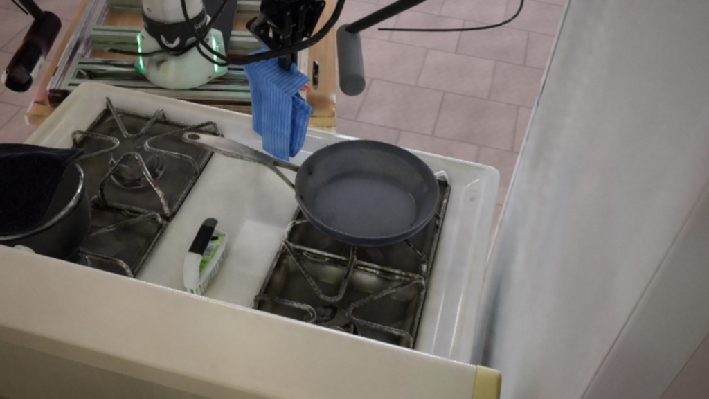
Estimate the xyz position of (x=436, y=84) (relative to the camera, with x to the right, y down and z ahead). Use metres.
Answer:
(0.344, -0.480, 2.879)

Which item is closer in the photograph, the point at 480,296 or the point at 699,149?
the point at 699,149

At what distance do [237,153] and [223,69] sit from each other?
0.490 metres

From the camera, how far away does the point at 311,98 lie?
4.745ft

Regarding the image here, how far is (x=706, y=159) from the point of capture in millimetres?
291

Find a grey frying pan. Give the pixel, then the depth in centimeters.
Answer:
[391,207], 101.5 centimeters

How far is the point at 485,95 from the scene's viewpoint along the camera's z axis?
284.9cm

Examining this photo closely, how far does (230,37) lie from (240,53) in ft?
0.136

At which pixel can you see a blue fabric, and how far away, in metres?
(282,118), 1.031 metres

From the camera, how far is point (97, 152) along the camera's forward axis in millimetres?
1068

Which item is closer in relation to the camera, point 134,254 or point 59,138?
point 134,254

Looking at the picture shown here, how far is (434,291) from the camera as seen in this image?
96.5cm

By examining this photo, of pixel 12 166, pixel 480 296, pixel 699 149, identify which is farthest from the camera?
pixel 480 296

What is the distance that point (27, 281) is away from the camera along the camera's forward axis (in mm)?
594

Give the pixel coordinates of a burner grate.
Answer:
(154, 117)

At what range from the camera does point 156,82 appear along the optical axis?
53.98 inches

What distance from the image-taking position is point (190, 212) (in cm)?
104.4

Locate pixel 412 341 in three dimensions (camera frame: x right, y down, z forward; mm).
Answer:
(75, 185, 894)

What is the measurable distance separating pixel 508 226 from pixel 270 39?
0.476 meters

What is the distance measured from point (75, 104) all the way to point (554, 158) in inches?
32.95
